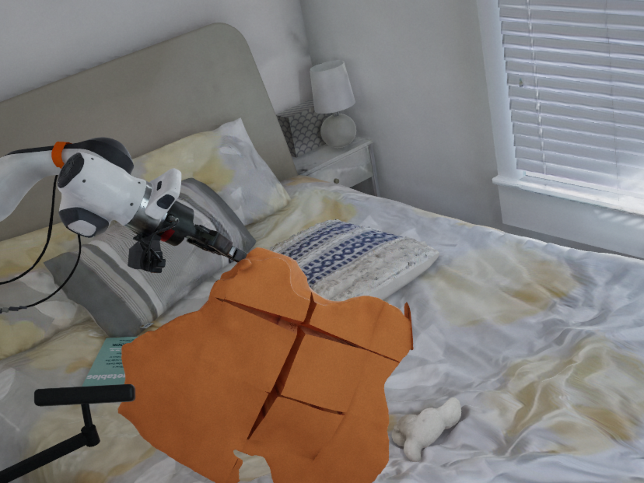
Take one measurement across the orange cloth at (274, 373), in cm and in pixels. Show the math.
Physical span ≈ 49.4 cm
Endpoints: (131, 342), (385, 398)
Span in pixels = √((385 - 131)² + (398 - 342)²) = 260 px
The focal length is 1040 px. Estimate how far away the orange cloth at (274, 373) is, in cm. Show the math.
Distance = focal length · physical span / span in pixels = 1040 · 49.4 / 260 = 197.6 cm
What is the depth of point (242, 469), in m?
2.395
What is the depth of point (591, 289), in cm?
277.9
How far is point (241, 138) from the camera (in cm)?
365.6
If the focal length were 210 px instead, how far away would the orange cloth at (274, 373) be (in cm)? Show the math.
Distance = focal length · physical span / span in pixels = 210 · 49.4 / 260 = 39.9 cm
